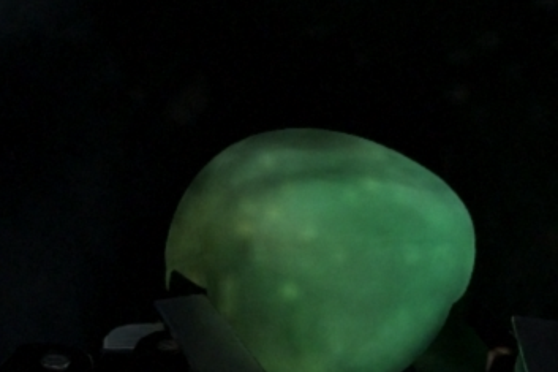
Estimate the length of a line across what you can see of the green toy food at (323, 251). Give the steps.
Real span ≈ 5.8 cm
Endpoints: (218, 154), (428, 348)
Apparent span = √((428 − 218)² + (348 − 154)²) = 286 px
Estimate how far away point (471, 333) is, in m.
0.140
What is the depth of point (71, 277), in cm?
19.9
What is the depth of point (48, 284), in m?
0.194
